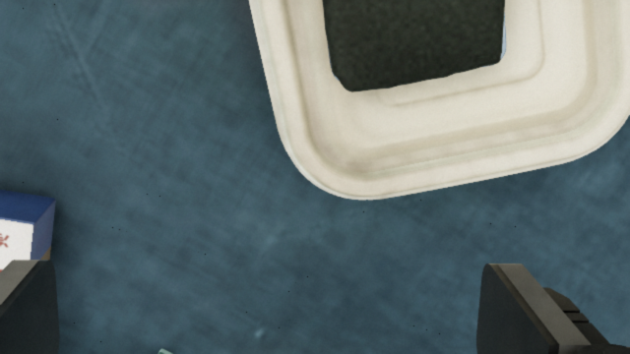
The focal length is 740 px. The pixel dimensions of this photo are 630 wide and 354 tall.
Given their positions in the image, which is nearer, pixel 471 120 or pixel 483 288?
pixel 483 288

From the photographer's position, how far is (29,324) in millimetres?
130

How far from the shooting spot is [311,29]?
0.243 meters

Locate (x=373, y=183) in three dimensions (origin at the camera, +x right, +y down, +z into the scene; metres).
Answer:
(0.020, 0.002, 0.255)

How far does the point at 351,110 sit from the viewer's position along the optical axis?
24.7 cm

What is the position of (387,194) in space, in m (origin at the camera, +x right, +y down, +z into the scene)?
(0.026, 0.006, 0.260)

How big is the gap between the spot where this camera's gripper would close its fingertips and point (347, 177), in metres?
0.105

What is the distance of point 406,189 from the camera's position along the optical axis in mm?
257

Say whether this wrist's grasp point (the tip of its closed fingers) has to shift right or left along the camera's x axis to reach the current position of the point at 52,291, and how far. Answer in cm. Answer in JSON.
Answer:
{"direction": "left", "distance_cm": 4.2}

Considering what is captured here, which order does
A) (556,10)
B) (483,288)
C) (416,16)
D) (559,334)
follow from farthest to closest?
(556,10) > (416,16) > (483,288) > (559,334)

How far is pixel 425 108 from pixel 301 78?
0.043 metres

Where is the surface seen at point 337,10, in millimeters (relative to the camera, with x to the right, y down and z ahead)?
(7, -49, 217)

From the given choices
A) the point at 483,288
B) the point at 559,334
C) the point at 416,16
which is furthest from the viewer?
the point at 416,16

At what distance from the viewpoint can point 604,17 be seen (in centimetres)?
24.8

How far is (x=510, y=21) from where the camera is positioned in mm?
240

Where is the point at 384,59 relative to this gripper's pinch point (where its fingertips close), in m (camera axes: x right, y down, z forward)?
(0.030, -0.060, 0.066)

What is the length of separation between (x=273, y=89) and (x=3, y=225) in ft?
0.394

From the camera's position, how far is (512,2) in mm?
238

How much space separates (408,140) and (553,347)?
0.471 feet

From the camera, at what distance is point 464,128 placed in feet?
0.822

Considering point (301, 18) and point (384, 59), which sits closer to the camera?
point (384, 59)

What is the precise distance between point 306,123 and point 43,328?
0.131 meters

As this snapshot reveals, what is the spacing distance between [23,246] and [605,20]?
0.748ft

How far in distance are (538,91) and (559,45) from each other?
16 millimetres

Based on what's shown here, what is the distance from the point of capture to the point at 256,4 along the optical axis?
242 mm

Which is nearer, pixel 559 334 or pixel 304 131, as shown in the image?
pixel 559 334

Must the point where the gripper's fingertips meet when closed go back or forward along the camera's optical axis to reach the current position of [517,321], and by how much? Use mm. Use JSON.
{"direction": "back", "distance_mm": 27}
